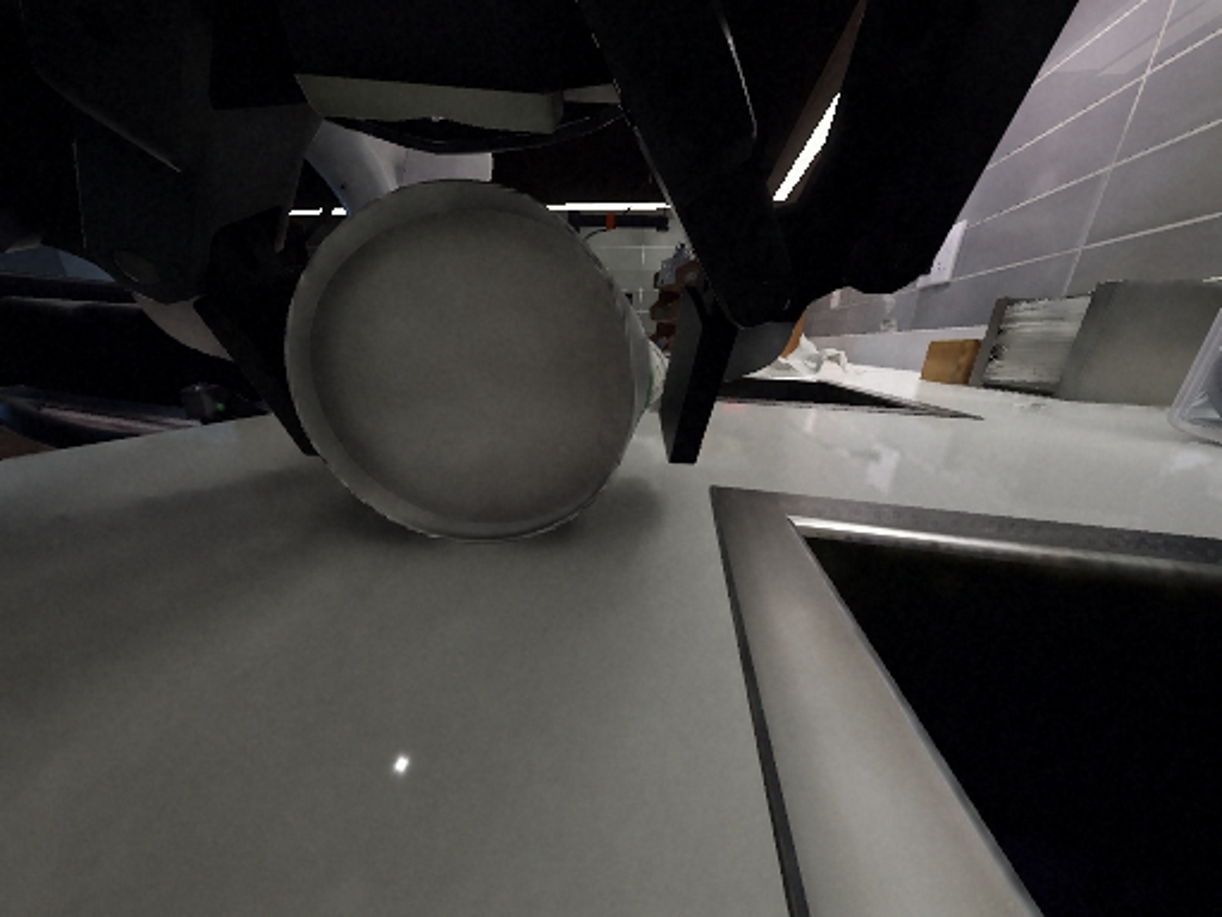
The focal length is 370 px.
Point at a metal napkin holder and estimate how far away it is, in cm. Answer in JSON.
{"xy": [1151, 359], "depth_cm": 34.9}
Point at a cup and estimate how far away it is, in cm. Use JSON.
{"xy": [538, 378], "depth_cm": 7.1}
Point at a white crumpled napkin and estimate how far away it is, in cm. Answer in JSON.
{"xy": [805, 349], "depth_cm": 67.4}
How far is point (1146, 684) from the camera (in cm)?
8.0
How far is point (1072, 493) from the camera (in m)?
0.116
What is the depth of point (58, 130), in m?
0.061
